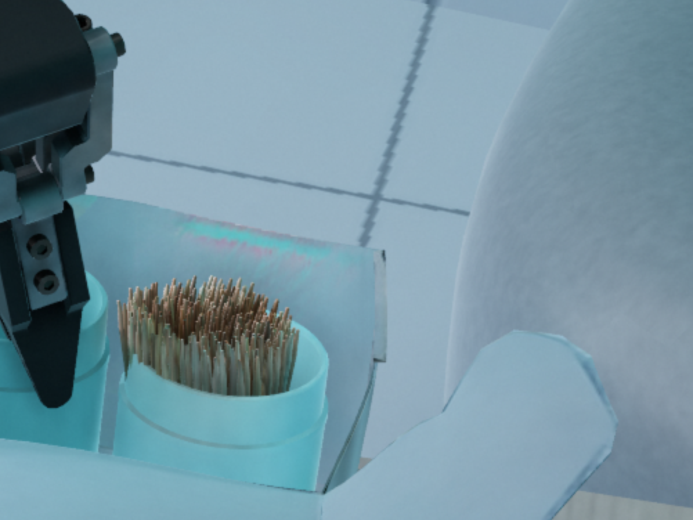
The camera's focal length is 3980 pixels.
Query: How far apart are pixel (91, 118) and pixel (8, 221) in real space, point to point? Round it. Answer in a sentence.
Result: The distance is about 4 cm.
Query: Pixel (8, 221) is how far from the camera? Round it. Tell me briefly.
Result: Close to 93 cm.
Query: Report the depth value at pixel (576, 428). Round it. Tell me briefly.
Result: 83 cm from the camera.
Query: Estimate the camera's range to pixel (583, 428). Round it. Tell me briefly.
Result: About 83 cm from the camera.
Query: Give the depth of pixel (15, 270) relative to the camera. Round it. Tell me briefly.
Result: About 93 cm.
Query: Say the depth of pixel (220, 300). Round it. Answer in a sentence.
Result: Pixel (220, 300) sits about 98 cm away.
